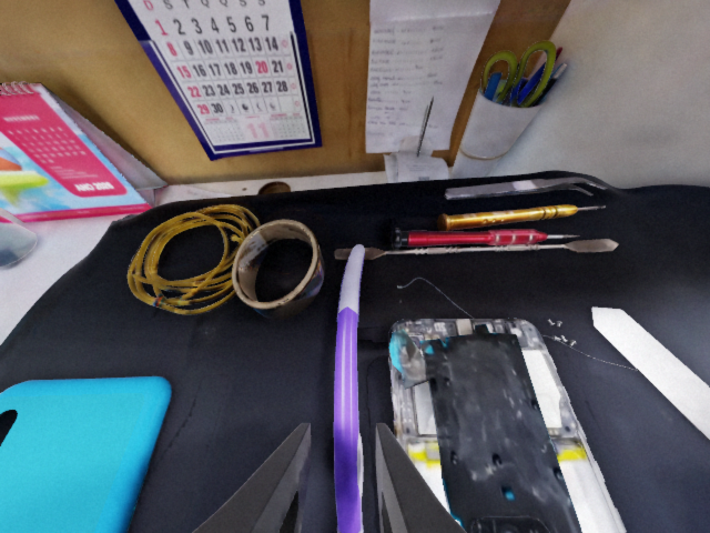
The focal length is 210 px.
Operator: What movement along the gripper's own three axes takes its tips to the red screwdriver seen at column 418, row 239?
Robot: right 4.0 centimeters / up 6.8 centimeters / forward 5.7 centimeters
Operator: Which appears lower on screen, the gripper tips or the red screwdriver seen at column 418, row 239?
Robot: the gripper tips
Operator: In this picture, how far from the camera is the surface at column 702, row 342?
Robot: 9.7 centimeters
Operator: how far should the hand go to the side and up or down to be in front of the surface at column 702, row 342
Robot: right 16.7 centimeters / up 1.8 centimeters
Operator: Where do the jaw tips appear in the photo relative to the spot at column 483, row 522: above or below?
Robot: above
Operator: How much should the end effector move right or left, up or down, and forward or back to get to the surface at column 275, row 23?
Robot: left 8.1 centimeters / up 30.2 centimeters / forward 18.0 centimeters
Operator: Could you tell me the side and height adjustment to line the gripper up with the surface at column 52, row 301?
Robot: left 16.2 centimeters / up 3.4 centimeters
